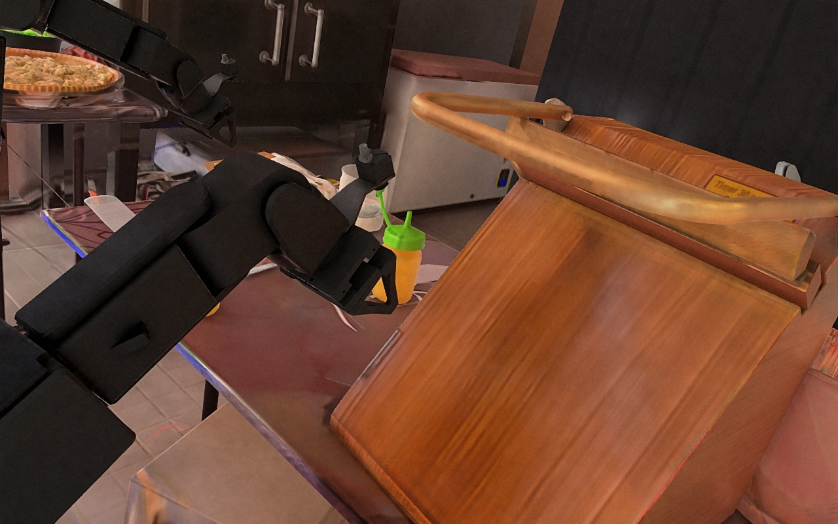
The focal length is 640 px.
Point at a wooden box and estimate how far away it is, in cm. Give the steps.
Pixel: (603, 248)
Edges: (425, 295), (797, 389)
Apparent size = sqrt((797 - 425)**2 + (389 - 295)**2) = 384 px
True size ~ 36.2 cm
Distance from the camera = focal length * true size / apparent size = 640 * 36.2 / 384 = 60.3 cm
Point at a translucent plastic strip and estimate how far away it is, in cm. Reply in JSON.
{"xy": [116, 215], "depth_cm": 102.8}
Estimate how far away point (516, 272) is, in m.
0.644
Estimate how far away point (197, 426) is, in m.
1.047
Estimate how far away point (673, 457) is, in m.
0.495
